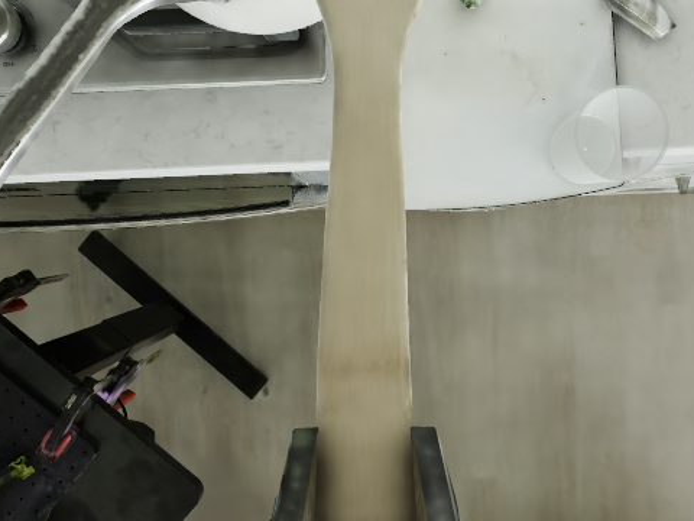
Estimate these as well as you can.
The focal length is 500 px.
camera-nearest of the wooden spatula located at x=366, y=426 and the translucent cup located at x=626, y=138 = The wooden spatula
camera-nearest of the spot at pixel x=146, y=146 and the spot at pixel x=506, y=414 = The spot at pixel x=146, y=146
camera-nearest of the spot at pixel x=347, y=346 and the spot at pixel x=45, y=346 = The spot at pixel x=347, y=346
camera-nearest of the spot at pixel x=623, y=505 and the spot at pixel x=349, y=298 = The spot at pixel x=349, y=298
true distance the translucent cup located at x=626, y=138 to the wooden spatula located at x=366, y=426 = 379 mm
